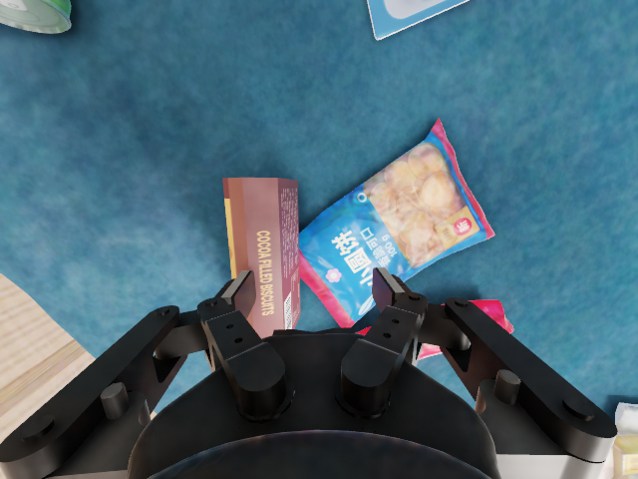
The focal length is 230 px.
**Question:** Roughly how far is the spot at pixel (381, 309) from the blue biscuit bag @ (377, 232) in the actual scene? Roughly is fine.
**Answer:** 0.09 metres

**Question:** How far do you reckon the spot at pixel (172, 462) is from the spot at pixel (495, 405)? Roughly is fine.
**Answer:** 0.08 metres

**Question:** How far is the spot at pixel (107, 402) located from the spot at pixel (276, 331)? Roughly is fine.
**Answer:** 0.05 metres

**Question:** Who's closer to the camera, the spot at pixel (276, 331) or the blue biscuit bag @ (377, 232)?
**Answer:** The spot at pixel (276, 331)

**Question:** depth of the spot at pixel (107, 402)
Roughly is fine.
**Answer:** 0.06 metres

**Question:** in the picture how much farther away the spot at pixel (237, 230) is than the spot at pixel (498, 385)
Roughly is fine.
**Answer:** 0.09 metres

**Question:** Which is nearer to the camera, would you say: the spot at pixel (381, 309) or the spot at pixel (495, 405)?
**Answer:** The spot at pixel (495, 405)

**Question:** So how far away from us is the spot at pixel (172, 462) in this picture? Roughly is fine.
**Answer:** 0.05 metres

